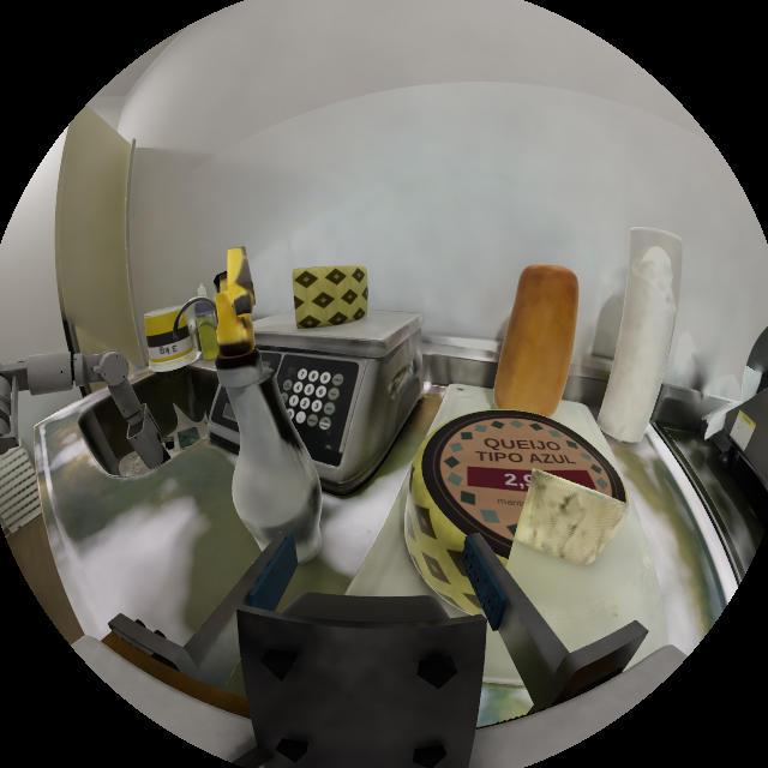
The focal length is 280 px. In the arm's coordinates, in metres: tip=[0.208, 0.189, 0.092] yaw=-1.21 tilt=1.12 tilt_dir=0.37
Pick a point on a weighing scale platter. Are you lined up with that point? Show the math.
Weighing scale platter: at (379, 331)
Spot straight below the gripper: (381, 618)
Offset right in the picture ≈ -0.003 m
Offset up in the picture ≈ 0.294 m
Picture right, in the arm's axes = (cos(yaw), sin(yaw)) = (cos(-1.21), sin(-1.21)) = (0.353, -0.936)
Picture up, in the arm's axes = (-sin(yaw), cos(yaw)) = (0.936, 0.353)
Move = offset right * picture right + offset up * picture up = -0.003 * (0.353, -0.936) + 0.294 * (0.936, 0.353) = (0.274, 0.107) m
Goal = tip + move = (0.208, 0.189) + (0.274, 0.107) = (0.482, 0.296) m
Distance to move = sqrt(0.274^2 + 0.107^2) = 0.294 m
Lined up (within 0.02 m)? 0.294 >= 0.02, so no
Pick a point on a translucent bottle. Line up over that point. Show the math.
Translucent bottle: at (263, 504)
Spot straight below the gripper: (381, 618)
Offset right in the picture ≈ -0.091 m
Offset up in the picture ≈ 0.059 m
Picture right, in the arm's axes = (cos(yaw), sin(yaw)) = (cos(-1.21), sin(-1.21)) = (0.353, -0.936)
Picture up, in the arm's axes = (-sin(yaw), cos(yaw)) = (0.936, 0.353)
Move = offset right * picture right + offset up * picture up = -0.091 * (0.353, -0.936) + 0.059 * (0.936, 0.353) = (0.023, 0.106) m
Goal = tip + move = (0.208, 0.189) + (0.023, 0.106) = (0.231, 0.295) m
Distance to move = sqrt(0.023^2 + 0.106^2) = 0.108 m
Already lined up (within 0.02 m)? 0.108 >= 0.02, so no
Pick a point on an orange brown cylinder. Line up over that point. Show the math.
Orange brown cylinder: at (535, 305)
Spot straight below the gripper: (381, 618)
Offset right in the picture ≈ 0.226 m
Offset up in the picture ≈ 0.303 m
Picture right, in the arm's axes = (cos(yaw), sin(yaw)) = (cos(-1.21), sin(-1.21)) = (0.353, -0.936)
Picture up, in the arm's axes = (-sin(yaw), cos(yaw)) = (0.936, 0.353)
Move = offset right * picture right + offset up * picture up = 0.226 * (0.353, -0.936) + 0.303 * (0.936, 0.353) = (0.363, -0.105) m
Goal = tip + move = (0.208, 0.189) + (0.363, -0.105) = (0.571, 0.084) m
Distance to move = sqrt(0.363^2 + (-0.105)^2) = 0.378 m
Already lined up (within 0.02 m)? 0.378 >= 0.02, so no
